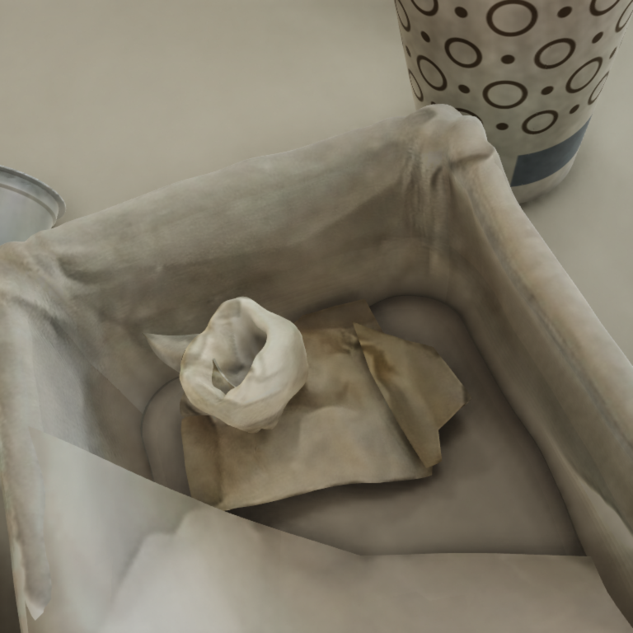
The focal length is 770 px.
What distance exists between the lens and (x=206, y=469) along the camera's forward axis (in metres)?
0.22

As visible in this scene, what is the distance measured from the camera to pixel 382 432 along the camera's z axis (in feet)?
0.75

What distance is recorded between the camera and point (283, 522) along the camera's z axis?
233mm

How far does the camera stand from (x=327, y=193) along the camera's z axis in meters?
0.22

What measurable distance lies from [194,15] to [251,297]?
199mm

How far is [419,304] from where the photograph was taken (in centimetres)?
26.2

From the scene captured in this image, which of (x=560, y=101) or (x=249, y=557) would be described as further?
(x=560, y=101)

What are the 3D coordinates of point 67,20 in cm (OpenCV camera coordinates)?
(-12.5, -14.9, 38.9)

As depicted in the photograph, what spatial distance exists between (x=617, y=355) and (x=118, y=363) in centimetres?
14.6

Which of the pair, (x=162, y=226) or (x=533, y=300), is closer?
(x=533, y=300)

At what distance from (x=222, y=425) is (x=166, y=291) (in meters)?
0.04

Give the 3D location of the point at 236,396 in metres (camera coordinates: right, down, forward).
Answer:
(-0.020, 0.020, 0.195)

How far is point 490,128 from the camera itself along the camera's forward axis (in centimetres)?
25.4

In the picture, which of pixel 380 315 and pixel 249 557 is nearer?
pixel 249 557

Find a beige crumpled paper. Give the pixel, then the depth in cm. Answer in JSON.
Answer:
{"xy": [436, 400], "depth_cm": 22.7}

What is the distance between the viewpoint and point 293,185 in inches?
8.38

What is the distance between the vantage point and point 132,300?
0.22 m

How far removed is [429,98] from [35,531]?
0.18 metres
